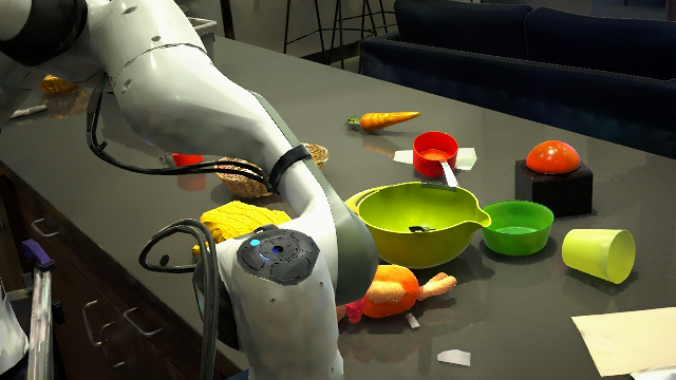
**Please tell me the depth of the red cup at (428, 160) as seen from the camera. Use a full sentence.**
The depth of the red cup at (428, 160) is 1.55 m.

**the cream paper at (645, 346) vs the spot at pixel (319, 154), which is further away
Use a full sentence.**
As for the cream paper at (645, 346) and the spot at pixel (319, 154), the farther away is the spot at pixel (319, 154).

**please estimate depth for the green round bowl at (527, 228)
Use a full sentence.**
Measured from the camera, the green round bowl at (527, 228) is 1.34 m away.

**How far does the camera sit from the black box at (548, 184)? Use a full sentence.**
Looking through the camera, the black box at (548, 184) is about 1.35 m away.

**how far the cream paper at (645, 346) from the orange carrot at (376, 118)
Use a full sentence.**
The straight-line distance between the cream paper at (645, 346) and the orange carrot at (376, 118) is 0.91 m.

**Depth of the orange carrot at (376, 118) from the viewer? Use a full sentence.**
The range from the camera to the orange carrot at (376, 118) is 1.81 m.

